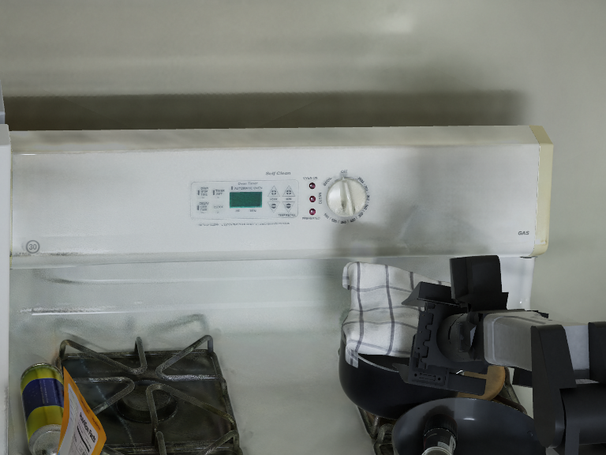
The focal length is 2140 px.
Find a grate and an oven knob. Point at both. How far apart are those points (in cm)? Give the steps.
Grate: pixel (60, 358), depth ≈ 286.1 cm
Oven knob: pixel (349, 196), depth ≈ 286.7 cm
Offset in the image plane ≈ 44.3 cm
Depth offset = 286.7 − 286.1 = 0.6 cm
Total distance = √(offset in the image plane² + depth offset²) = √(44.3² + 0.6²) = 44.3 cm
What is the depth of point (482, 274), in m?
2.465
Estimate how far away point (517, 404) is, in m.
2.803
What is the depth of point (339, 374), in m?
2.763
